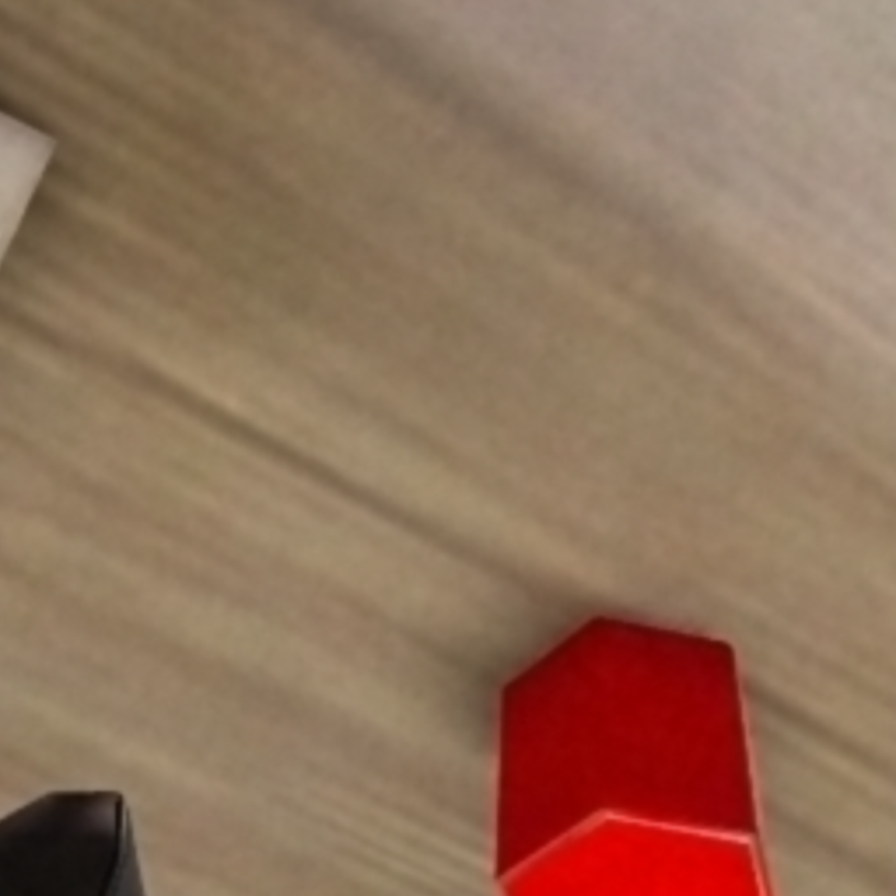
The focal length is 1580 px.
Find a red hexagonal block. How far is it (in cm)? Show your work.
Position in the image: (624, 726)
Edge pixels: (497, 824), (759, 787)
Apparent span = √((759 - 497)² + (824 - 787)²) = 265 px
True span ≈ 3.8 cm
Distance = focal length × true span / apparent span = 1580 × 3.8 / 265 = 22.7 cm
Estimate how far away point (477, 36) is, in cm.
19.1
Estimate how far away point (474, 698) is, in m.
0.255
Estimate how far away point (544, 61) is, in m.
0.193
